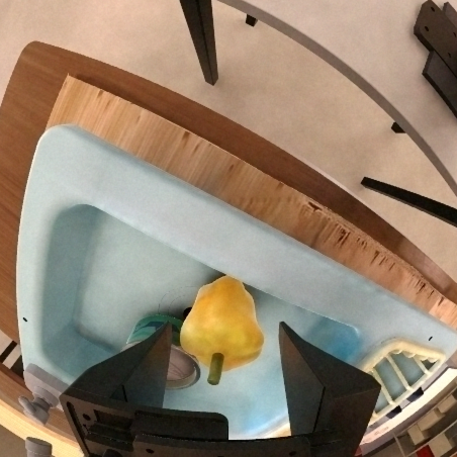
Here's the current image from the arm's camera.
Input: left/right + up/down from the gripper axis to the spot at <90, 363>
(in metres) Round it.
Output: 0.12 m left and 0.06 m down should do it.
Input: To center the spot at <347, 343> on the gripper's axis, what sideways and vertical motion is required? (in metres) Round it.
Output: Go 0.09 m right and 0.02 m down.
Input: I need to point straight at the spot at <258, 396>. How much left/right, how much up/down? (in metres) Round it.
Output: Translate 0.03 m right and 0.11 m down.
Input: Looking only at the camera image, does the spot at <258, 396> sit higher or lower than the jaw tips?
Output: The spot at <258, 396> is lower in the camera image.
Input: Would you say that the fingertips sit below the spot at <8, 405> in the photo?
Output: No.
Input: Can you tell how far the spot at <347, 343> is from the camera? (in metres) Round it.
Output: 0.15 m or so.
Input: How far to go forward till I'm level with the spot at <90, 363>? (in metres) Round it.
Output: Approximately 0.03 m.
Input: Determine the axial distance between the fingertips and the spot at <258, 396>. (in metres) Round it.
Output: I'd say 0.06 m.
